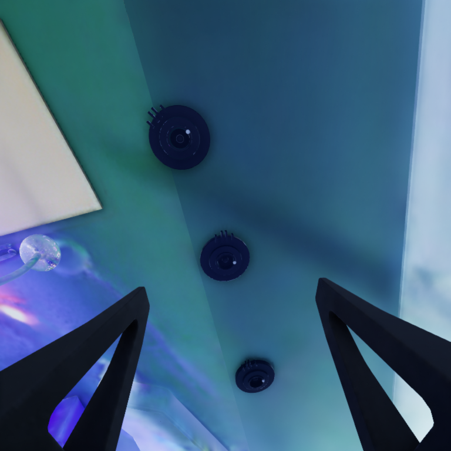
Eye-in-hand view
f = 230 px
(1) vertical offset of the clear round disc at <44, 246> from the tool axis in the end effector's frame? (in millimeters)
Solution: down by 37
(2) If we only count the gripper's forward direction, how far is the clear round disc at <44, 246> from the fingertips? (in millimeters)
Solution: 97
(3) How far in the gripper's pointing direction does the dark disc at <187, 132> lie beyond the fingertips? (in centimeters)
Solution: 13.1
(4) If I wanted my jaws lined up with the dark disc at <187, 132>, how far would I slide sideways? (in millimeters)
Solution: left by 35
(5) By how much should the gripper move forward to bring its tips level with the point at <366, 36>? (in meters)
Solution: 0.175
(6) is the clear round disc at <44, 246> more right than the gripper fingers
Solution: no
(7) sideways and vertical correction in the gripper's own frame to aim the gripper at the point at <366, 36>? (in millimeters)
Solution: right by 122 / up by 134
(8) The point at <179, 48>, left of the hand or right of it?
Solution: left
